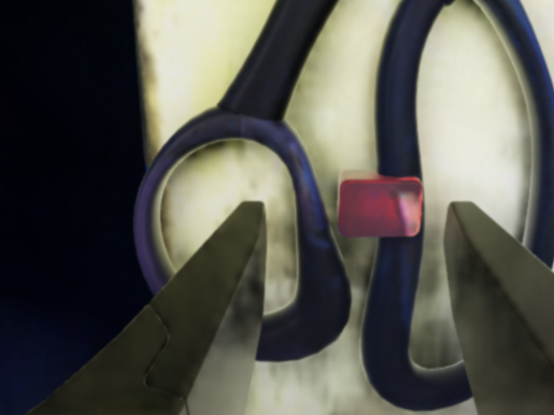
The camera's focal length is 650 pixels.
<question>Could you estimate how far the spot at column 64, row 34 is from the camera in millimeters? Number only.</question>
<answer>324</answer>
<question>Tell me if the spot at column 434, row 284 is farther away than the spot at column 170, row 381. Return a boolean.</question>
<answer>True</answer>
<question>In terms of depth, which comes first from the camera: the spot at column 74, row 2 or the spot at column 300, row 413?</question>
<answer>spot at column 300, row 413</answer>
<question>Find the distance between the spot at column 552, row 218 and the camera. Measure in millimeters. Number only.</question>
<answer>118</answer>
